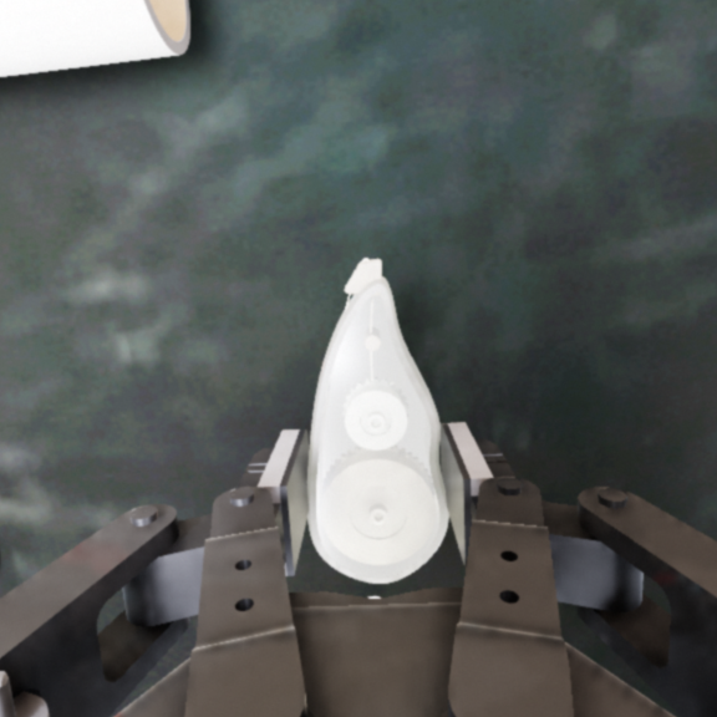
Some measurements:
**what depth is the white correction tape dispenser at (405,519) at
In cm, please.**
Roughly 15.2 cm from the viewpoint.

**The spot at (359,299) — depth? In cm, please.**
13.7 cm or so.

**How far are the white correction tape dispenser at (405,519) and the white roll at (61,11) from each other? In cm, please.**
About 16.7 cm.

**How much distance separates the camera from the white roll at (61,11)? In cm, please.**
Estimated at 13.8 cm.

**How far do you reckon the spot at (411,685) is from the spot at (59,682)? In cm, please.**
About 5.4 cm, straight-line.

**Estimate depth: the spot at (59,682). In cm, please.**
The camera is 8.4 cm from the spot at (59,682).

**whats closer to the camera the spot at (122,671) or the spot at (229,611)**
the spot at (229,611)

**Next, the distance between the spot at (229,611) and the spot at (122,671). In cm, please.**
Approximately 3.9 cm.

